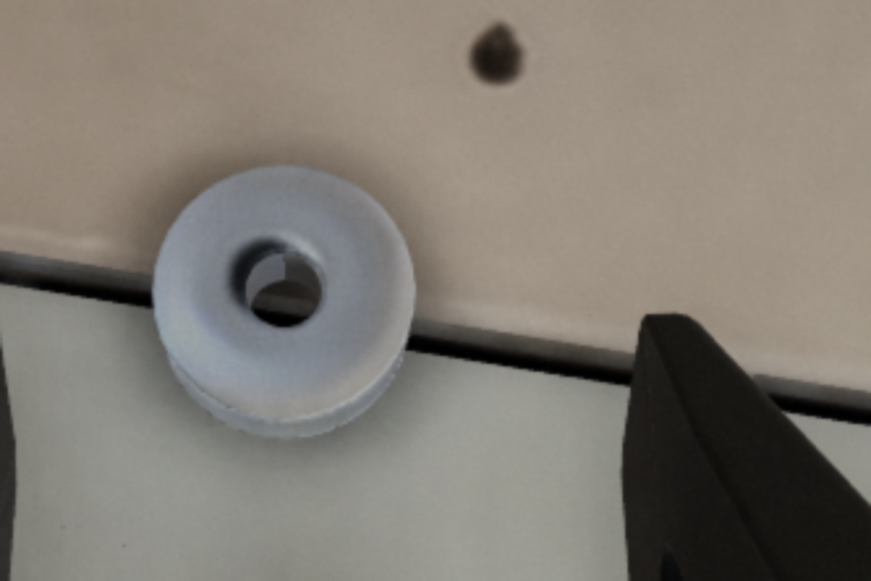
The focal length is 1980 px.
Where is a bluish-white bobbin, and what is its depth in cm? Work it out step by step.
Pixel: (362, 338)
Opposite edges: (243, 170), (329, 428)
Span in pixels = sqrt((329 - 243)**2 + (428 - 170)**2) = 272 px
Actual span ~ 2.2 cm
Distance from the camera = focal length * actual span / span in pixels = 1980 * 2.2 / 272 = 16.0 cm
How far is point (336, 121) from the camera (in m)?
0.172
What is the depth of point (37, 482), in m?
0.162
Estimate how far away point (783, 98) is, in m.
0.173
